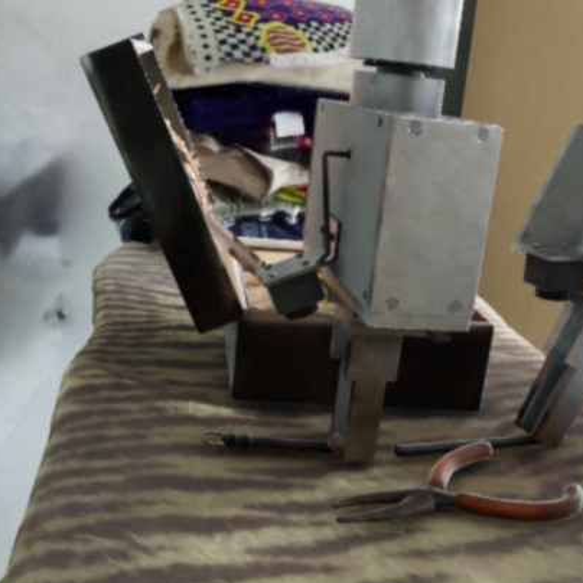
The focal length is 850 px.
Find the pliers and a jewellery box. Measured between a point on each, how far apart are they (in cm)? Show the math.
Pliers: at (427, 495), depth ≈ 38.1 cm
Jewellery box: at (194, 253), depth ≈ 45.0 cm
Difference across the image ≈ 16.1 cm
Depth difference = 45.0 - 38.1 = 6.9 cm
Distance = sqrt(difference across the image^2 + depth difference^2) = sqrt(16.1^2 + 6.9^2) = 17.5 cm
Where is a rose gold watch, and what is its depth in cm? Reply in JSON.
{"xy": [248, 443], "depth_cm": 42.1}
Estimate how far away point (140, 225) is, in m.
0.863
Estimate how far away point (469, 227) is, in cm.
33.4
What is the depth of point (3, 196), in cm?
113.9
